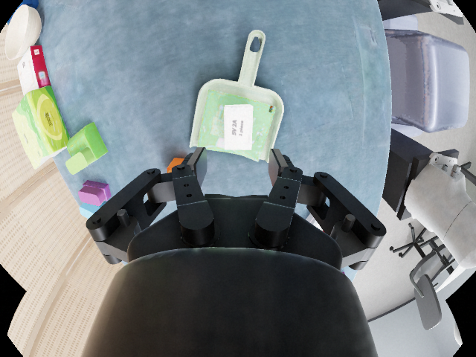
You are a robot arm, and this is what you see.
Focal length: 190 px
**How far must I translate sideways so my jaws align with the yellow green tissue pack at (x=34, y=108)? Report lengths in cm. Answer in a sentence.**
The sideways correction needed to align the end effector with the yellow green tissue pack at (x=34, y=108) is 34.8 centimetres left.

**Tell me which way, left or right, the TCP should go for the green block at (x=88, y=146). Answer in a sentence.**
With the gripper as reference, the green block at (x=88, y=146) sits to the left.

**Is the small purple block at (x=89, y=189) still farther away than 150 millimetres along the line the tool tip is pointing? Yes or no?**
no

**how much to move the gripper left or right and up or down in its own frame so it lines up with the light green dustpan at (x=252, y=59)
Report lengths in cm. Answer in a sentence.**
The alignment correction needed for the light green dustpan at (x=252, y=59) in gripper coordinates is 1.7 centimetres right and 9.1 centimetres up.

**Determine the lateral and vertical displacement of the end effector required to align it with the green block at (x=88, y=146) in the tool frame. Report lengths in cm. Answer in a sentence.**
Aligning the claw with the green block at (x=88, y=146) in the gripper frame takes 24.9 centimetres left and 1.2 centimetres down.

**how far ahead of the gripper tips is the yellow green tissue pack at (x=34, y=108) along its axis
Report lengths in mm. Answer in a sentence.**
The remaining forward travel before the fingers are even with the yellow green tissue pack at (x=34, y=108) is 67 millimetres.

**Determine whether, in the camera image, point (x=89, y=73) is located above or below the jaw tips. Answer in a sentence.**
Point (x=89, y=73) appears above the jaw tips in the camera image.

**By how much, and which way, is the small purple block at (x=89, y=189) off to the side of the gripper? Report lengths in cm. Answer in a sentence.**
The horizontal offset in the image from the tool tip to the small purple block at (x=89, y=189) is 29.8 centimetres left.

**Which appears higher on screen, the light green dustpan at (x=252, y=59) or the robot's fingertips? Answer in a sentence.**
In the image, the light green dustpan at (x=252, y=59) appears higher than the robot's fingertips.

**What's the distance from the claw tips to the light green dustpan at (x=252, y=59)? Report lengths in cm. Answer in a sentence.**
The Euclidean distance from the gripper fingertips to the light green dustpan at (x=252, y=59) is 14.5 centimetres.

